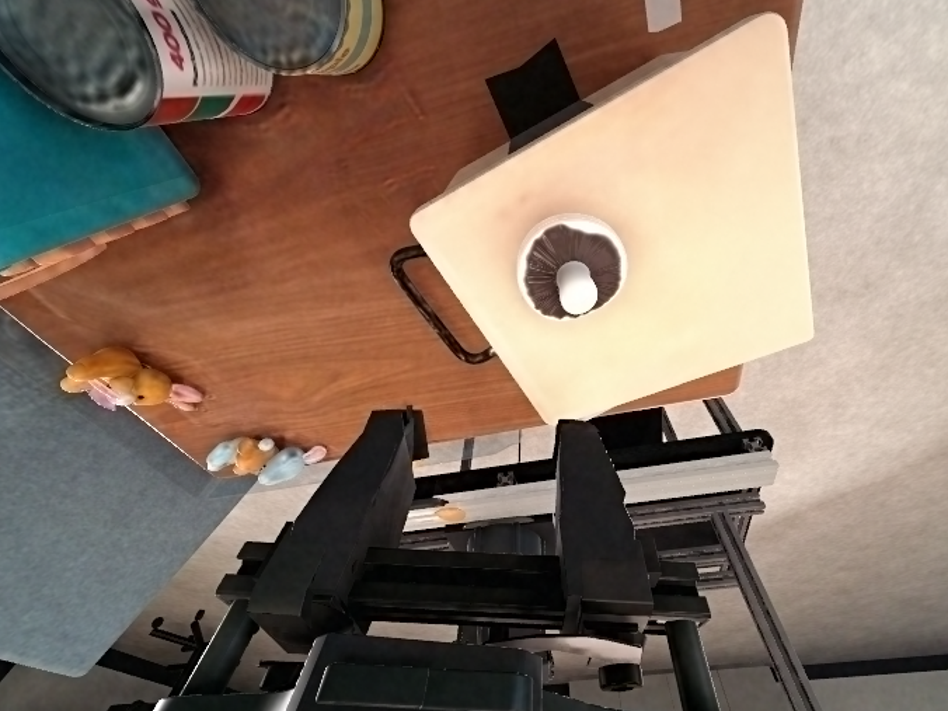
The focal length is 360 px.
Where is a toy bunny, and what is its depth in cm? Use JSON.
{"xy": [112, 383], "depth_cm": 29.4}
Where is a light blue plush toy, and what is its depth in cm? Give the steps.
Pixel: (261, 456)
Opposite edges: (263, 483), (269, 438)
Apparent size = √((269 - 263)² + (483 - 438)²) = 45 px
Physical size ≈ 4.3 cm
Depth = focal length × physical size / apparent size = 360 × 4.3 / 45 = 34.4 cm
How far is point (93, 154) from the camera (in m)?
0.167
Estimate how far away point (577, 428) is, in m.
0.100
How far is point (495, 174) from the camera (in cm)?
14.1
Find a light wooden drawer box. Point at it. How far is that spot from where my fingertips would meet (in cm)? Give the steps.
Where the fingertips would meet: pixel (488, 430), depth ≈ 11.3 cm
Light wooden drawer box: pixel (727, 279), depth ≈ 16.9 cm
Ahead = object depth - fingertip depth = 16.9 - 11.3 = 5.6 cm
Right of the fingertips ≈ 10.6 cm
Down from the fingertips ≈ -5.6 cm
Distance = √(ahead² + right² + down²) = √(5.6² + 10.6² + (-5.6)²) = 13.2 cm
